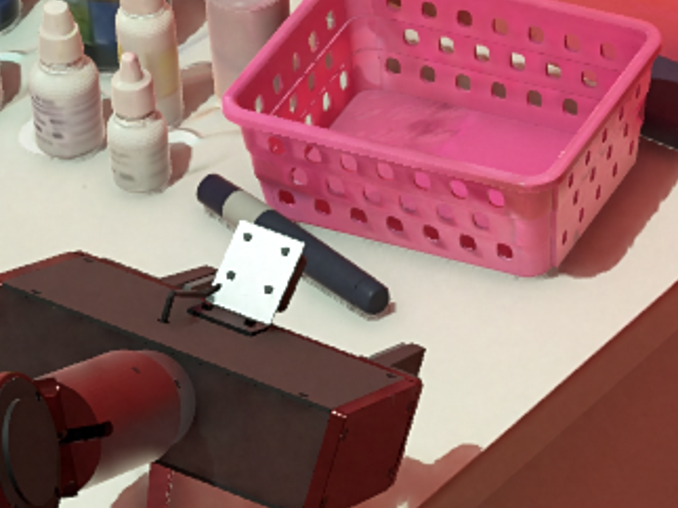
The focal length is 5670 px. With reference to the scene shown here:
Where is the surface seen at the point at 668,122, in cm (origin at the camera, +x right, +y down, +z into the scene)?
(13.9, -5.5, 240.0)

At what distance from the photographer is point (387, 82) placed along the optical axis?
2.45m

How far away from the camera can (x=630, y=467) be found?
2.40 m

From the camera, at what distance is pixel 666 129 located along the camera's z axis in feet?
7.87

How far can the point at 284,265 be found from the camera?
2.14 metres

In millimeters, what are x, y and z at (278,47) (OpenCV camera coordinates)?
(-26, -87, 2384)

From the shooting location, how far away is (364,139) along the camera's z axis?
2324mm

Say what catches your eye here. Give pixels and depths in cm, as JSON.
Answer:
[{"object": "pink plastic basket", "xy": [425, 177], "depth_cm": 240.0}]

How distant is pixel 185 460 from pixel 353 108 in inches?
15.52

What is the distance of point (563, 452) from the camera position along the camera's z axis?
2.35 metres

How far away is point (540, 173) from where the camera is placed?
2.40 meters

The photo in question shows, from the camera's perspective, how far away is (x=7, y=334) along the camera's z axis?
6.887 ft
